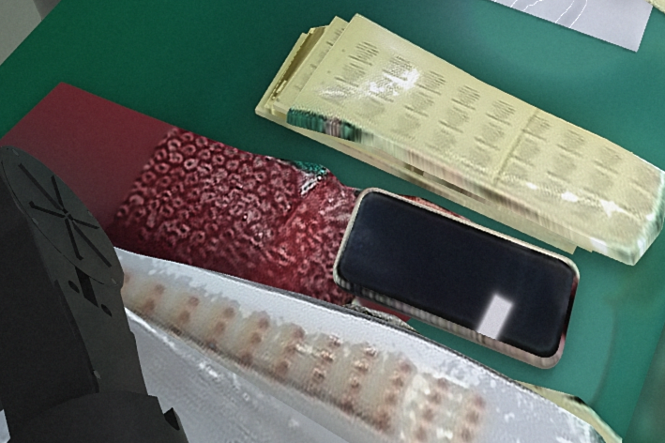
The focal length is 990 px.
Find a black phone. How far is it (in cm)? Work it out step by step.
Location: (476, 289)
Edges: (344, 235), (570, 318)
Apparent size = sqrt((570 - 344)^2 + (318 - 235)^2) = 241 px
Real size ≈ 16.6 cm
Distance = focal length * real size / apparent size = 990 * 16.6 / 241 = 68.2 cm
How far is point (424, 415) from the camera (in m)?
0.620
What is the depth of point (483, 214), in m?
0.724
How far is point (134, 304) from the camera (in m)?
0.645
